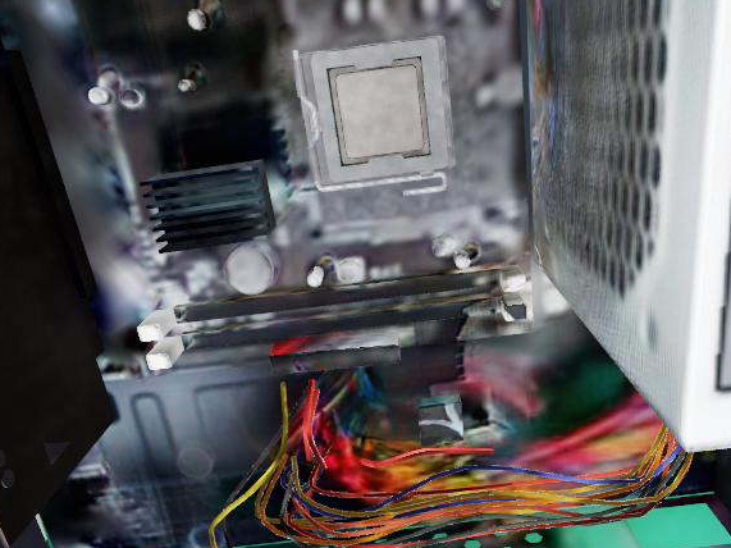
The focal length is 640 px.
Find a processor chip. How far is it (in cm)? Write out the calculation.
Location: (368, 122)
Opposite edges: (334, 117), (426, 105)
Apparent size = √((426 − 334)² + (117 − 105)²) = 93 px
True size ≈ 3.4 cm
Depth = focal length × true size / apparent size = 640 × 3.4 / 93 = 23.4 cm
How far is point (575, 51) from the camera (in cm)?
18.4
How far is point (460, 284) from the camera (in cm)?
26.5
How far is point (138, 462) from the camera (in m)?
0.314
